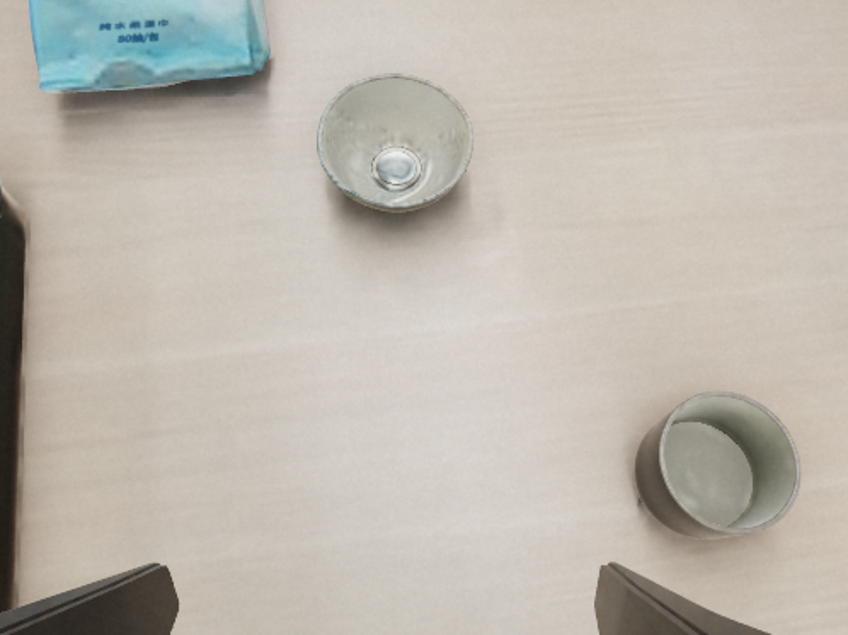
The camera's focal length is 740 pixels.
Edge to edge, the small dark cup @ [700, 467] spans 6 centimetres.
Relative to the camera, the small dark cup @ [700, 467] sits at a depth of 32 centimetres.
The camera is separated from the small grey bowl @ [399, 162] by 37 centimetres.
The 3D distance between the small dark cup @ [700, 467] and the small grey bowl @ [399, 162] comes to 20 centimetres.
